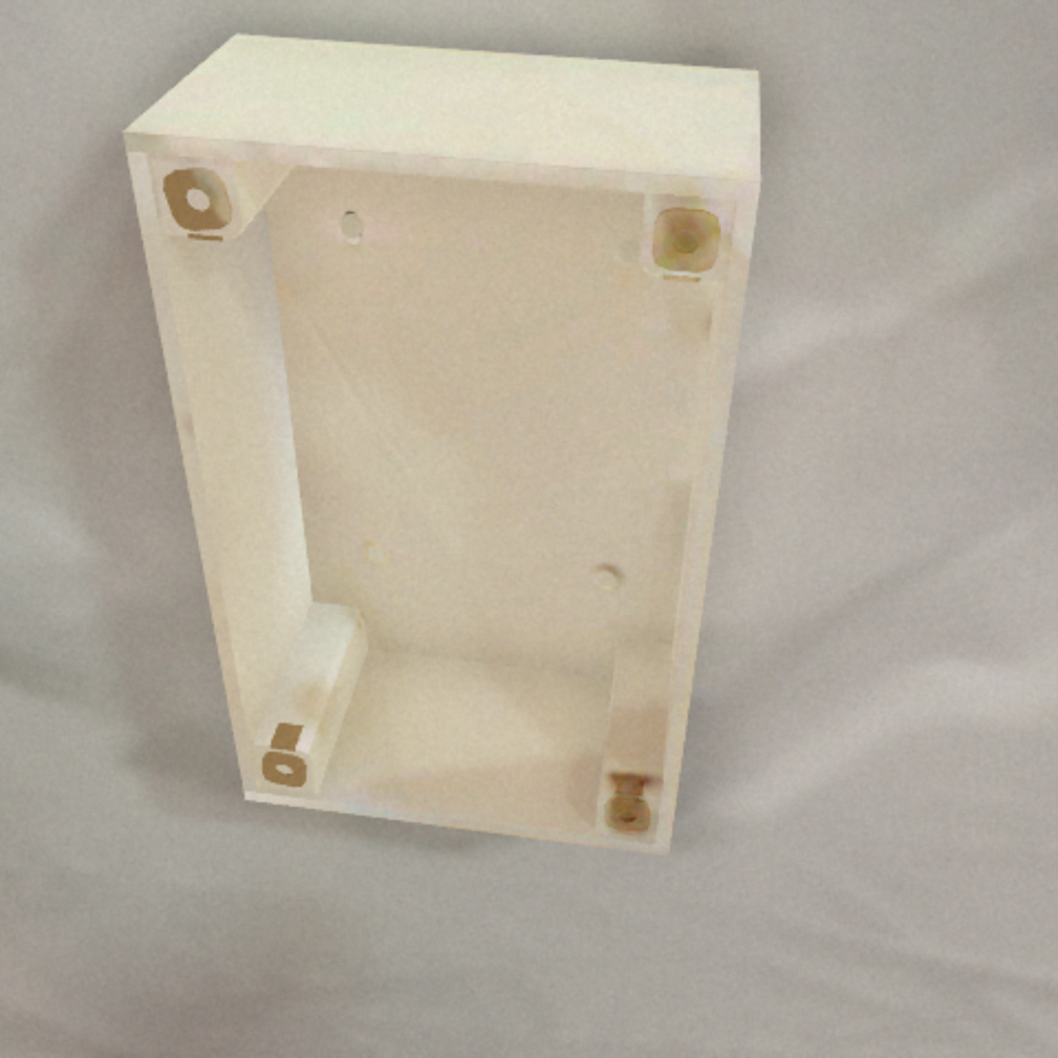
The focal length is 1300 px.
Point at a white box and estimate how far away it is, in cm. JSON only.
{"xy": [404, 411], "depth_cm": 19.8}
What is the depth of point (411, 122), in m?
0.143
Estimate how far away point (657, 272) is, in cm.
14.1
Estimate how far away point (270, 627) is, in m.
0.203
